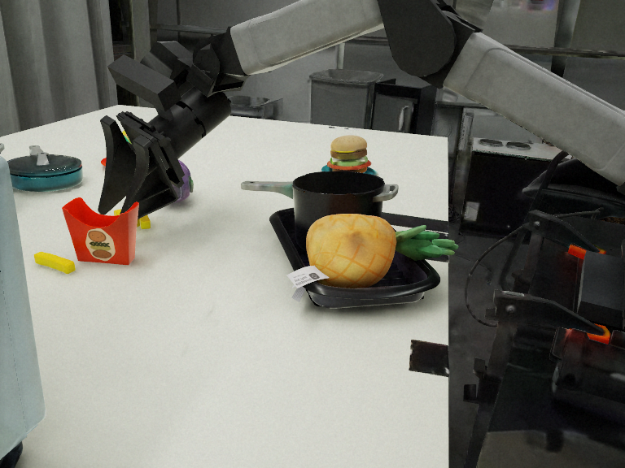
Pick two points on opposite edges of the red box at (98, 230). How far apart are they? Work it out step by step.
Actual span ≈ 7.1 cm
Opposite edges: (68, 228), (135, 234)
Span in pixels = √((135 − 68)² + (234 − 228)²) = 67 px
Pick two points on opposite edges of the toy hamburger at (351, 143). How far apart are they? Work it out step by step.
Actual span ≈ 6.4 cm
Opposite edges: (331, 143), (367, 143)
Span in pixels = 367 − 331 = 36 px
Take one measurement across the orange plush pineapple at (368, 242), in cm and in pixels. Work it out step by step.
Actual span ≈ 7.3 cm
Opposite edges: (362, 214), (377, 282)
Span in pixels = √((377 − 362)² + (282 − 214)²) = 70 px
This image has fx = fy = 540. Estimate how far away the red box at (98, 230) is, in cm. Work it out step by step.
Depth = focal length × actual span / span in pixels = 540 × 7.1 / 67 = 57.2 cm
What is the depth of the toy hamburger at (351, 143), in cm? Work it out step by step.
Depth = focal length × actual span / span in pixels = 540 × 6.4 / 36 = 96.0 cm
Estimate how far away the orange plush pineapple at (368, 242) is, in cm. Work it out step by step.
Depth = focal length × actual span / span in pixels = 540 × 7.3 / 70 = 56.3 cm
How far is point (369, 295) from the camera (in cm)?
52.8
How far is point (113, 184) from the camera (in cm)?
67.4
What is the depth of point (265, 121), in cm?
143.5
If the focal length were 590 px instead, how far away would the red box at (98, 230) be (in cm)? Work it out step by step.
Depth = focal length × actual span / span in pixels = 590 × 7.1 / 67 = 62.5 cm
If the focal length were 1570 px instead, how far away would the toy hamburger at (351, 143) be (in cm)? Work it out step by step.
Depth = focal length × actual span / span in pixels = 1570 × 6.4 / 36 = 279.1 cm
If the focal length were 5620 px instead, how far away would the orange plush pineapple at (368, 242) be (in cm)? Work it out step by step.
Depth = focal length × actual span / span in pixels = 5620 × 7.3 / 70 = 586.1 cm
